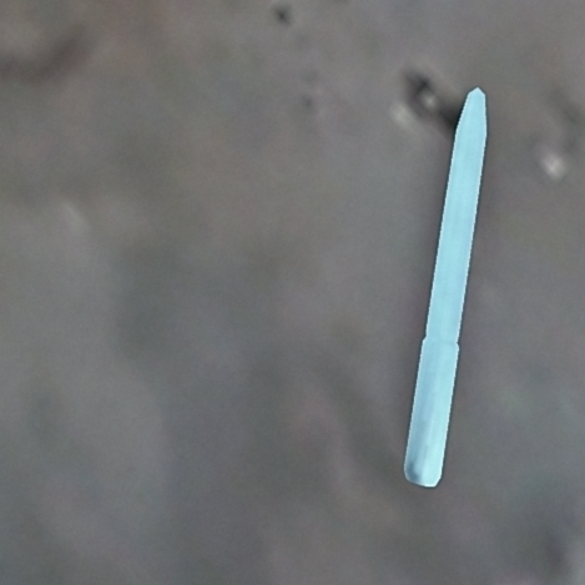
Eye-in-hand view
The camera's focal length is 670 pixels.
the pale blue pen at pixel <472, 144> distance from lens:
0.180m
pixel <454, 206>–pixel <483, 114> distance:
0.027m
pixel <483, 114> camera distance:
0.181m
camera depth of pixel <428, 465>:
0.181m
est. distance pixel <428, 424> to the pale blue pen at pixel <472, 144>:
0.075m
Euclidean distance pixel <437, 455> to pixel <428, 465>:
0.003m
distance pixel <472, 146> to pixel <457, 207>:
0.017m
range to pixel <428, 424>:
0.181m
